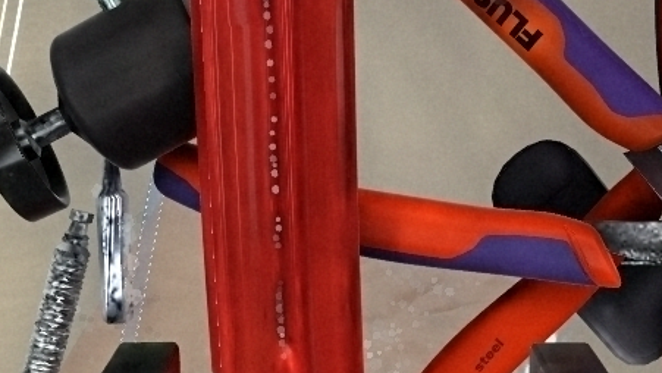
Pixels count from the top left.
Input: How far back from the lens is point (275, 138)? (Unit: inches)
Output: 8 inches or so.
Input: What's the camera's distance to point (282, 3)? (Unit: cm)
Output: Somewhere near 20 centimetres.
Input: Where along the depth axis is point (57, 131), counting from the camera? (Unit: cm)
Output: I'd estimate 24 centimetres.
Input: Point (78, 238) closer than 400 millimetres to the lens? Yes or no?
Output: yes
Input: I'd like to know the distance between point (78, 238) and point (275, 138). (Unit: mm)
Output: Straight line: 62 millimetres.
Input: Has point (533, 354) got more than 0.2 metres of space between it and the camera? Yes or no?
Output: no
